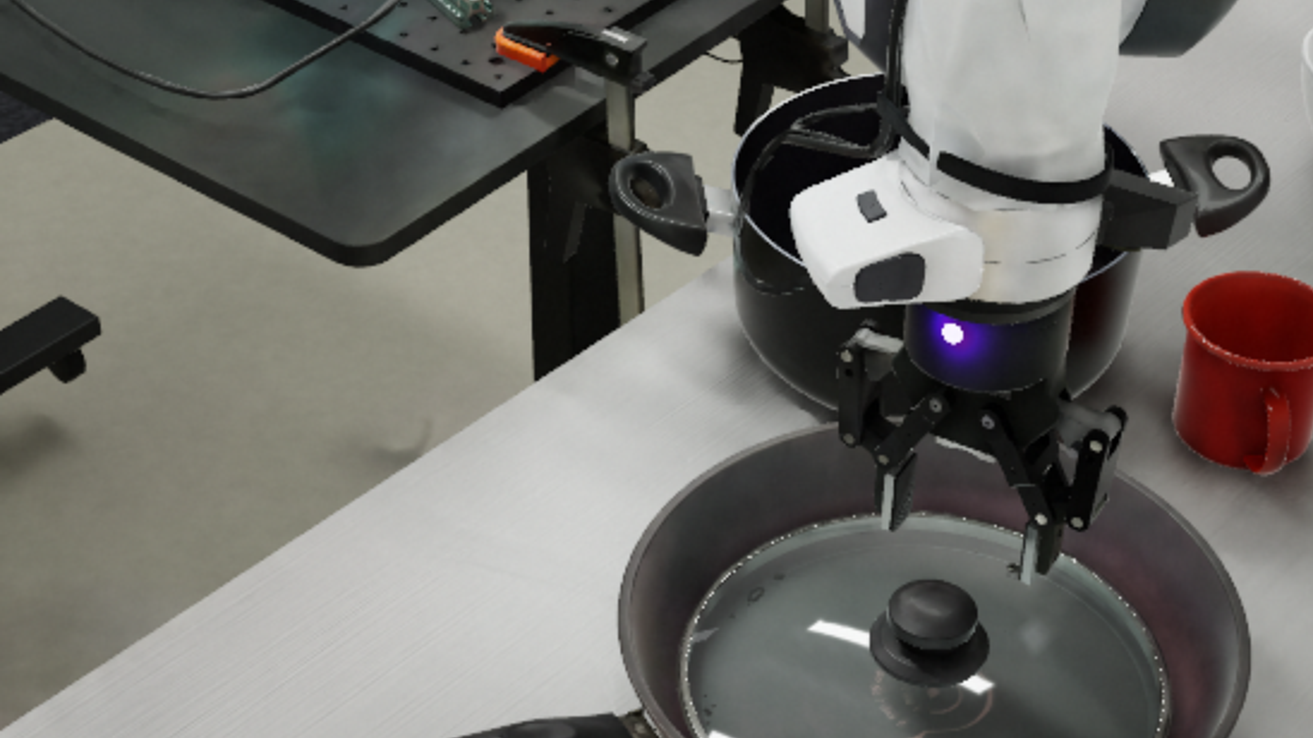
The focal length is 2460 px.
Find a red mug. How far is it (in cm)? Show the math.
Location: (1244, 353)
Opposite edges: (1217, 464), (1279, 273)
Size in the image = √((1279 − 1217)² + (464 − 273)²) = 201 px
Actual size ≈ 11.6 cm
Depth = focal length × actual size ÷ size in the image = 2460 × 11.6 ÷ 201 = 142.0 cm
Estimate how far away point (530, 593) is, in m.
1.300
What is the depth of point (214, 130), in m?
1.433
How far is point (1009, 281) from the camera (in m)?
1.041
